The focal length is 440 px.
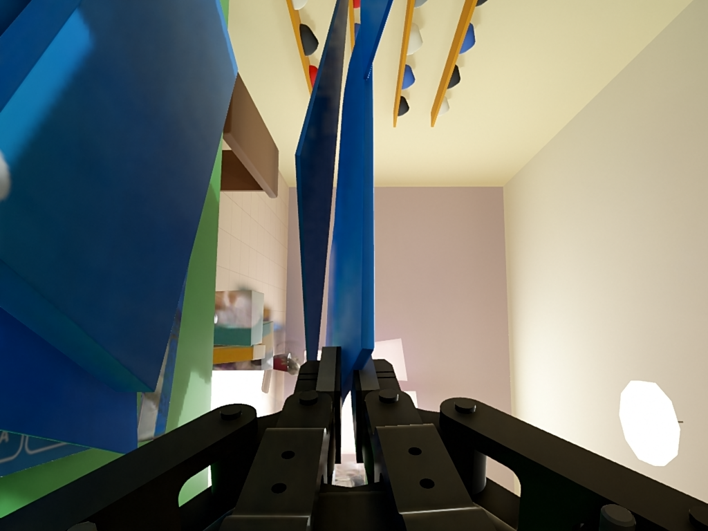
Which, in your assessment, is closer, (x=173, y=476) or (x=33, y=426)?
(x=173, y=476)

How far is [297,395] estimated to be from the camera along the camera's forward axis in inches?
4.50

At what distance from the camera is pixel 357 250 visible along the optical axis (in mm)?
149

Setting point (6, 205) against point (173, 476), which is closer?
point (173, 476)

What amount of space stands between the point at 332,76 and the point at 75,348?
0.194 m

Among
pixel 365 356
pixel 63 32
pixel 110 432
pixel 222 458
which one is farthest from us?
pixel 110 432

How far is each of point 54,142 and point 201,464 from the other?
0.138 meters

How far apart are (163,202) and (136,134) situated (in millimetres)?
42

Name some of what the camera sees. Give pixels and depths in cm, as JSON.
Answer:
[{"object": "flat blue box", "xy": [348, 274], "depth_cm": 16.4}]

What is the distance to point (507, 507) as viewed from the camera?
0.101 m

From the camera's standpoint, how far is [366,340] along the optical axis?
4.77 inches

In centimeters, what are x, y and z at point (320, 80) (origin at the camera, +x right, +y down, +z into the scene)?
(-1.5, -8.5, 20.1)

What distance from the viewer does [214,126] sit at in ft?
1.111

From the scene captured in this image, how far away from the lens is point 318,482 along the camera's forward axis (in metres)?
0.076

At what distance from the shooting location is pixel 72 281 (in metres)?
0.171

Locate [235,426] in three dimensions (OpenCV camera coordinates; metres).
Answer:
(-0.027, 0.037, 0.100)

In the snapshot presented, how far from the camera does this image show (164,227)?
0.250 metres

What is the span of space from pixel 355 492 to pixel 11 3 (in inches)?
8.88
